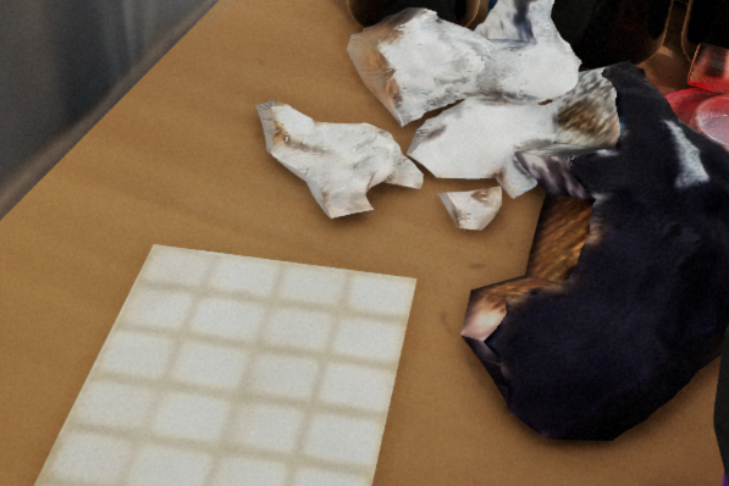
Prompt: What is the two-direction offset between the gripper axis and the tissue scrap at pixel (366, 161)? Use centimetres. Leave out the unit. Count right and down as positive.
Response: [-0.9, 9.7]

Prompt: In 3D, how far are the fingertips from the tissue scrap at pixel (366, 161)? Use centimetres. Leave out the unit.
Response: 37.6

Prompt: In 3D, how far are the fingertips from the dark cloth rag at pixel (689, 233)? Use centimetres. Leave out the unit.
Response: 32.5

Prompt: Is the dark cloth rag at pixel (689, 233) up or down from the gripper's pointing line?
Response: down

